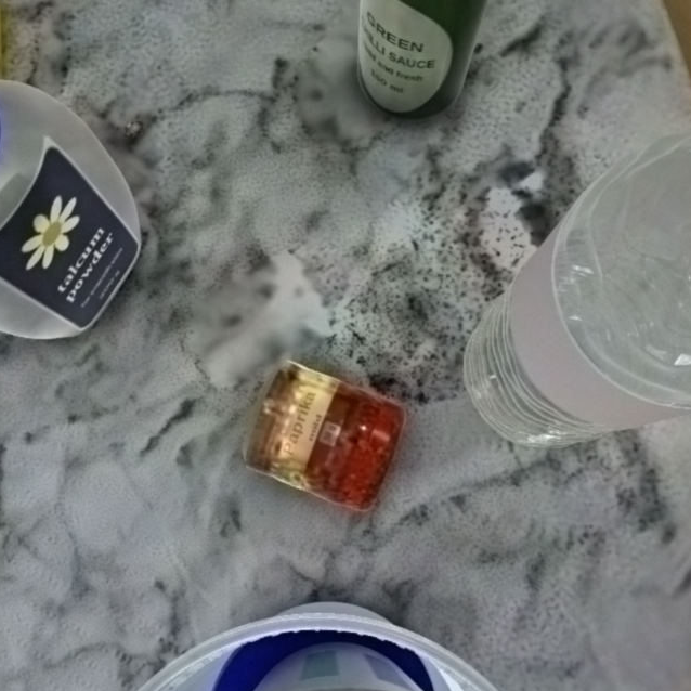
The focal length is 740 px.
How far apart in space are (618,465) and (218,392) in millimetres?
171

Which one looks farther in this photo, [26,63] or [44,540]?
[26,63]

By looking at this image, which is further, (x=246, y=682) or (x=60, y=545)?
(x=60, y=545)

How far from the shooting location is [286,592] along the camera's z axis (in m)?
0.297

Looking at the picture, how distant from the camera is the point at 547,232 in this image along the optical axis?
1.080 ft

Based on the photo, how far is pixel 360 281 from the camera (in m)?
0.324

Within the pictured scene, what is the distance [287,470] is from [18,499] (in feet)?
0.393

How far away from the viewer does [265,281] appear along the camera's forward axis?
32.4 centimetres

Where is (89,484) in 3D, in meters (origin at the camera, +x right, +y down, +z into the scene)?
(-0.106, 0.058, 0.305)

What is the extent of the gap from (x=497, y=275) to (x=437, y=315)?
32mm

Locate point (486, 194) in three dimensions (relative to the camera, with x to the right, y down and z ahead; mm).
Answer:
(62, -66, 332)

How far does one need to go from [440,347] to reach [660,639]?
0.148 m

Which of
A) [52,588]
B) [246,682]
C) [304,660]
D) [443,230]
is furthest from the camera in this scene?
[443,230]

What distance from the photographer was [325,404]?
26.9 centimetres

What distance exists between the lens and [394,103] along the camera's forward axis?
325 millimetres

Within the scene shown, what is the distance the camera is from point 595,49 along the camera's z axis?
34.7 cm

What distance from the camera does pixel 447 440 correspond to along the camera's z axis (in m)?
0.310
